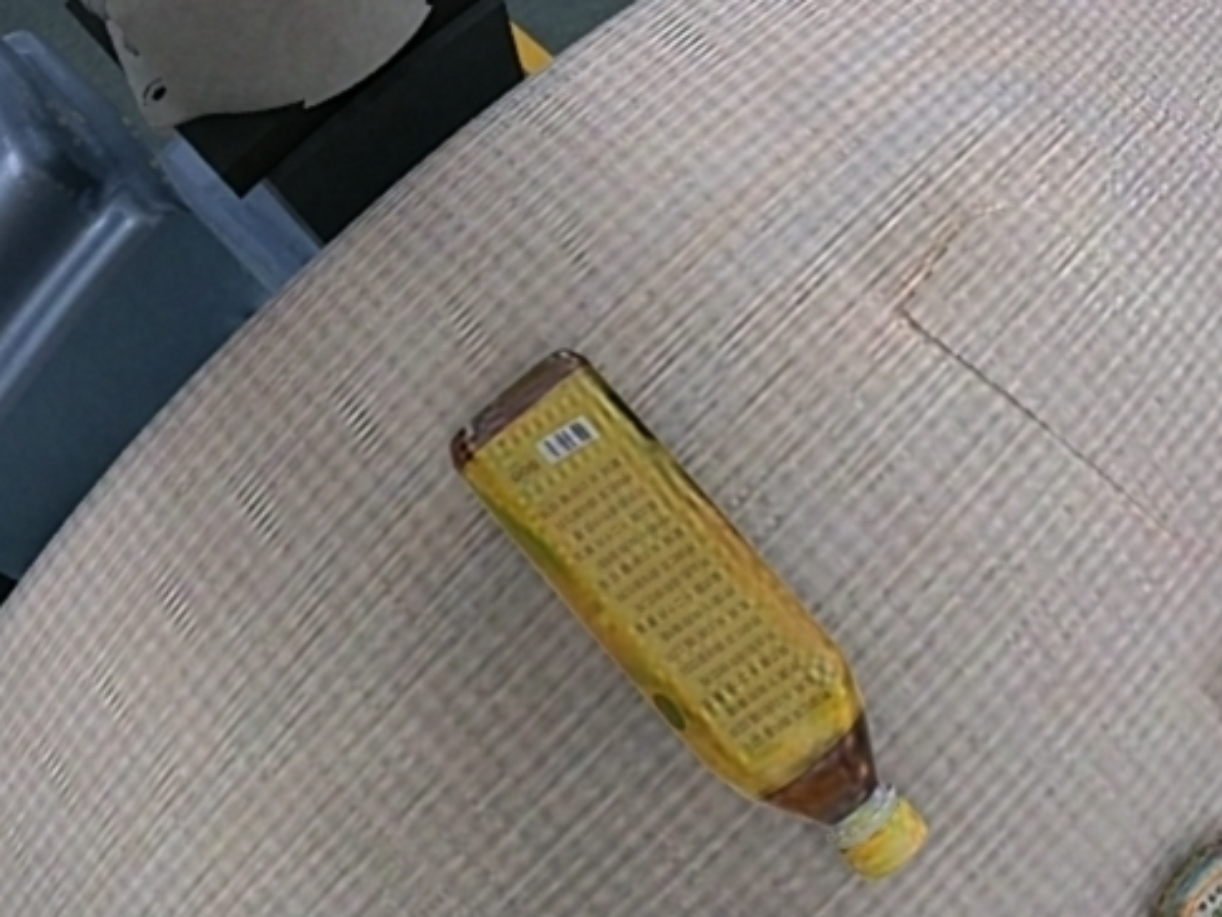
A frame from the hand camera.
[request] Actual length of the drink bottle located at [578, 489], please. [centimeters] Digits only.
[reply] 18.9
[request] How wide must the gripper open to fit around the drink bottle located at [578, 489]? [centimeters] Digits only.
[reply] 5.7
[request] Work out how far the drink bottle located at [578, 489] is from the camera's viewpoint. [centimeters] Digits only.
[reply] 27.0
